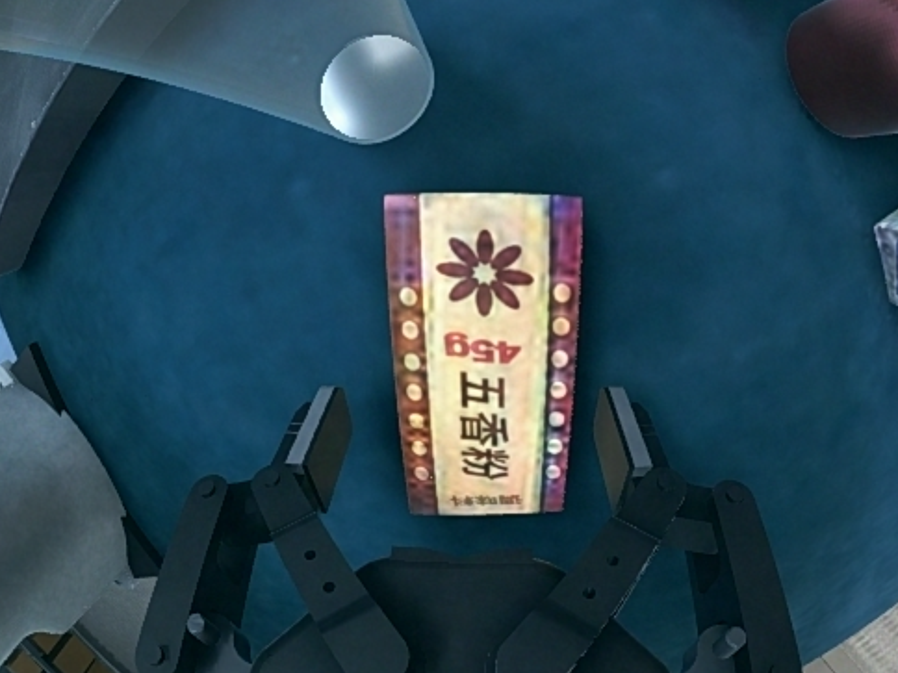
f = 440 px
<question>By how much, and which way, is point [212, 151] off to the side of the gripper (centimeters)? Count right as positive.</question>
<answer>-10.4</answer>
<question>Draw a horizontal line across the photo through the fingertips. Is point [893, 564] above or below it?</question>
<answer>below</answer>
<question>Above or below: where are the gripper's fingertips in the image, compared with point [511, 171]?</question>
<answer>below</answer>
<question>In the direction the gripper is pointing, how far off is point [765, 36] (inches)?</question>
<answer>2.0</answer>
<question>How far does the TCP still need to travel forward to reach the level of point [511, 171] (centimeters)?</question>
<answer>3.4</answer>
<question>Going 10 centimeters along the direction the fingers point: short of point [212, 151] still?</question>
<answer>no</answer>
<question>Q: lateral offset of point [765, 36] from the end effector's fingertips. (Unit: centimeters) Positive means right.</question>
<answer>+11.5</answer>
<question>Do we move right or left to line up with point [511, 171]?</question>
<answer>right</answer>
